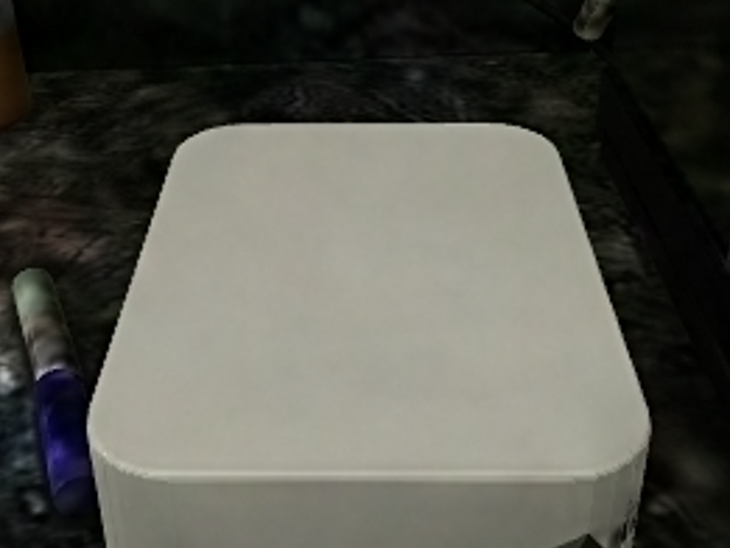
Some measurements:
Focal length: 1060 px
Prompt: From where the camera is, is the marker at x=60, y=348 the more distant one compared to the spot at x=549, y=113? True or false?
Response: False

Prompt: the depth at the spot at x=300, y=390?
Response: Maybe 0.14 meters.

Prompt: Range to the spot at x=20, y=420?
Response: I'd estimate 0.41 meters.

